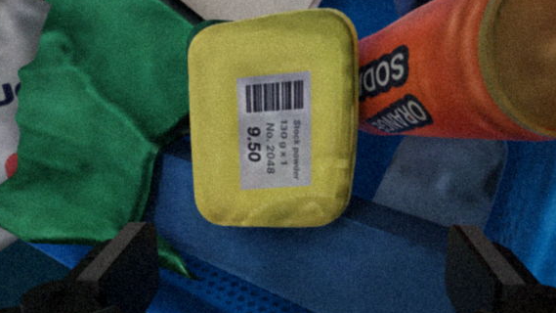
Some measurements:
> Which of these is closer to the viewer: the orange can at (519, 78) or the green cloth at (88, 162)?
The orange can is the nearer one.
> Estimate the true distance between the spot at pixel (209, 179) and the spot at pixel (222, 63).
Close to 5.4 cm.
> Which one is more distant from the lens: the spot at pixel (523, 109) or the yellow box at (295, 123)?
Probably the yellow box at (295, 123).
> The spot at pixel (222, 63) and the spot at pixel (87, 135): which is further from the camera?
The more distant is the spot at pixel (87, 135).
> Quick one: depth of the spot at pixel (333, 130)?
The camera is 21.3 cm from the spot at pixel (333, 130).
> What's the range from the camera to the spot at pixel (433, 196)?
Close to 24.6 cm.
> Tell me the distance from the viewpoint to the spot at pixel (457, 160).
23.8 cm.
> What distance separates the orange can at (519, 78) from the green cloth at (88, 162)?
That's roughly 24.1 cm.
